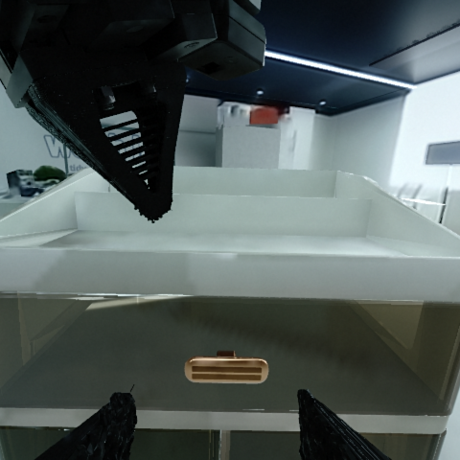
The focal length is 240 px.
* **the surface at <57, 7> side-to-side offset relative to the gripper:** 4.7 cm to the left.
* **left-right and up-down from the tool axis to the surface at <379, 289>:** 6.4 cm to the right / 3.5 cm up.
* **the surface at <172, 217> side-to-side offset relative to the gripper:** 3.3 cm to the left.
